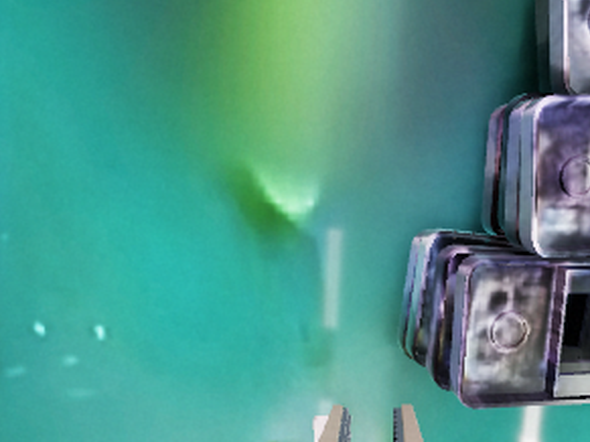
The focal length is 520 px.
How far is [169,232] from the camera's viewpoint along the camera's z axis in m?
0.218

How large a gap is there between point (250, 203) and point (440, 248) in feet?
0.259

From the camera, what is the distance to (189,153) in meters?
0.216

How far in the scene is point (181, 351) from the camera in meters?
0.222

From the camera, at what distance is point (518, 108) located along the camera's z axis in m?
0.186

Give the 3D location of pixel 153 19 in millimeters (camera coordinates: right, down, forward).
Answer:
(-47, -72, 213)

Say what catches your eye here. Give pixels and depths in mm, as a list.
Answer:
- stack housing (588, 153): 176 mm

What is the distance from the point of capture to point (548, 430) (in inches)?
9.05

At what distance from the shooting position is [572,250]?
0.173 meters

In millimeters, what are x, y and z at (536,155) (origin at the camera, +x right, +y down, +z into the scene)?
(85, -22, 170)

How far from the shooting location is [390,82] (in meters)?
0.216

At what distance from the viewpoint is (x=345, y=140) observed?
0.714 feet
